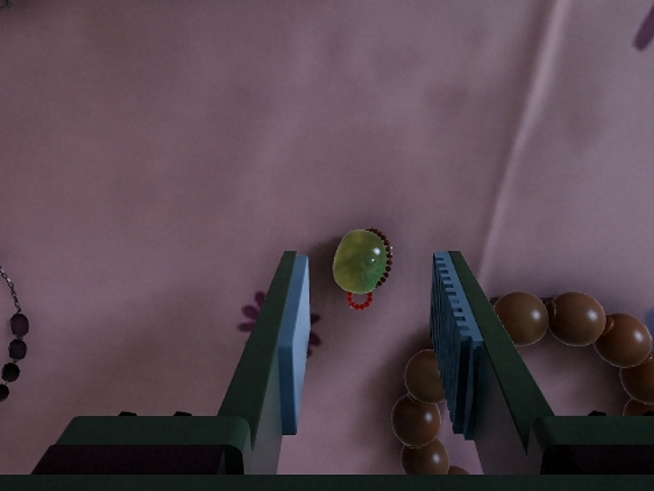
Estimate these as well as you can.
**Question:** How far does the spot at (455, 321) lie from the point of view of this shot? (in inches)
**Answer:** 5.0 in.

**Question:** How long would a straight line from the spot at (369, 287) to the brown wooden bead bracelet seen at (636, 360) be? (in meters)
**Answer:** 0.083 m.

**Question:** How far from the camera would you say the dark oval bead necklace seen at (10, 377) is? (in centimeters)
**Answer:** 19.8 cm.

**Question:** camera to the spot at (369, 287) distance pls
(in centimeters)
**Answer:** 17.0 cm.

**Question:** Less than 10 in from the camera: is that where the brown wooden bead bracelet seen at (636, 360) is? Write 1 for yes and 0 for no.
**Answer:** 1

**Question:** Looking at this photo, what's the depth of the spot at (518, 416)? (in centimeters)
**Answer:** 9.5 cm.

